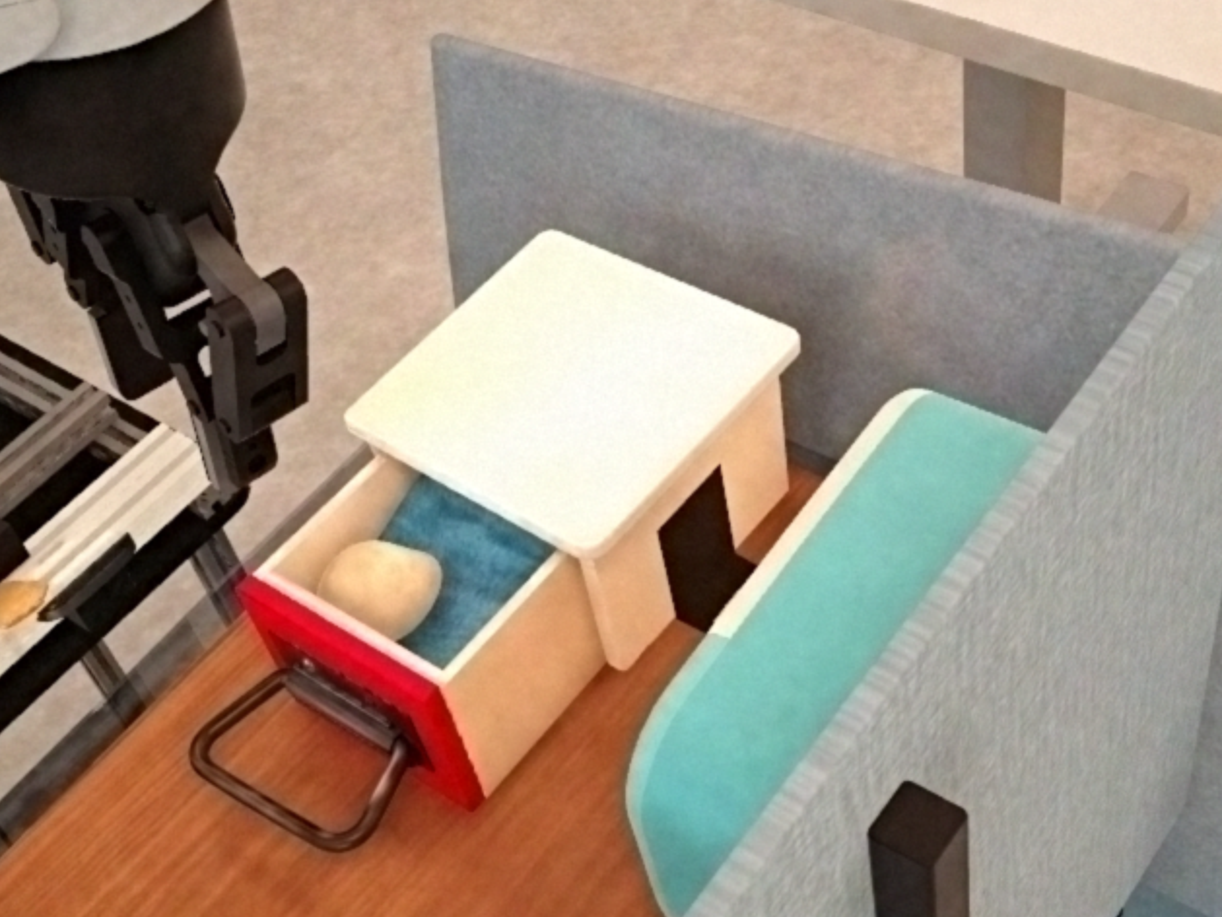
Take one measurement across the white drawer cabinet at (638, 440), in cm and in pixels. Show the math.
Physical span ≈ 17.0 cm
Opposite edges: (472, 293), (746, 536)
Span in the image = √((746 - 472)² + (536 - 293)²) = 366 px
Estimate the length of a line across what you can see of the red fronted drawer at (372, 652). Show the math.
Physical span ≈ 13.8 cm
Opposite edges: (266, 559), (508, 773)
Span in the image = √((508 - 266)² + (773 - 559)²) = 323 px
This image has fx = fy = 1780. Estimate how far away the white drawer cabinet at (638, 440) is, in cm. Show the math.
Distance from the camera = focal length · physical span / span in the image = 1780 · 17.0 / 366 = 82.7 cm
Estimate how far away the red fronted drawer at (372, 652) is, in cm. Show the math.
Distance from the camera = focal length · physical span / span in the image = 1780 · 13.8 / 323 = 76.0 cm
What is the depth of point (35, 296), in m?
2.07
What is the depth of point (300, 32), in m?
2.35
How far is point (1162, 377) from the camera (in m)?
0.54
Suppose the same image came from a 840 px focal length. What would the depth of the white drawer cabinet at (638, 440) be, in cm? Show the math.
Distance from the camera = focal length · physical span / span in the image = 840 · 17.0 / 366 = 39.0 cm
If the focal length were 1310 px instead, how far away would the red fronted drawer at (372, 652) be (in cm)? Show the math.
Distance from the camera = focal length · physical span / span in the image = 1310 · 13.8 / 323 = 56.0 cm
